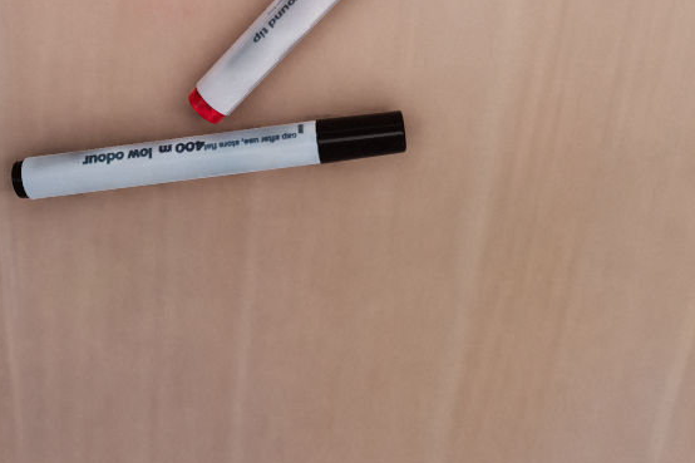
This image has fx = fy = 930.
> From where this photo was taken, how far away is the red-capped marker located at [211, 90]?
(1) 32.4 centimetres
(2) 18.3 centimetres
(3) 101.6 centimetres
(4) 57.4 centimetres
(1) 32.4 centimetres
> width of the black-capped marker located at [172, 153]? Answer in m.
0.015 metres
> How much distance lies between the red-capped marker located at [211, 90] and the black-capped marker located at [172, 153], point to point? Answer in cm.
2.8 centimetres
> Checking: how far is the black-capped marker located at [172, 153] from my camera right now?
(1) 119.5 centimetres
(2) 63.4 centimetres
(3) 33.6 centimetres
(3) 33.6 centimetres
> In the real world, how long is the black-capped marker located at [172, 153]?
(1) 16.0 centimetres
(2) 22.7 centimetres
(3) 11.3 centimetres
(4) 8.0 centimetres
(3) 11.3 centimetres
